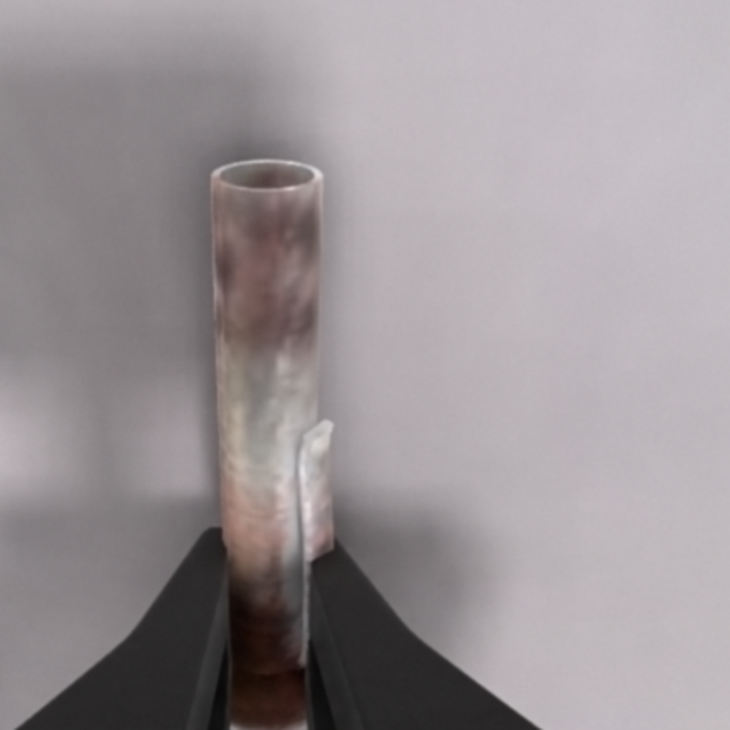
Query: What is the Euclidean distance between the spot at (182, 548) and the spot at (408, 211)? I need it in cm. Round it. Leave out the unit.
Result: 6
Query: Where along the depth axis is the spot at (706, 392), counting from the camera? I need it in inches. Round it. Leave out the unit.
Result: 5
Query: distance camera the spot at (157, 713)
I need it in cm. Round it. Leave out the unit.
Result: 6
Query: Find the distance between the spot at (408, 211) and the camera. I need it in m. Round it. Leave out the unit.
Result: 0.10
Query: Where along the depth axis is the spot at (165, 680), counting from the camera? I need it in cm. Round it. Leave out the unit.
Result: 7
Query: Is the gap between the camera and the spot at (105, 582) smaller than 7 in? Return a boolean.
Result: true
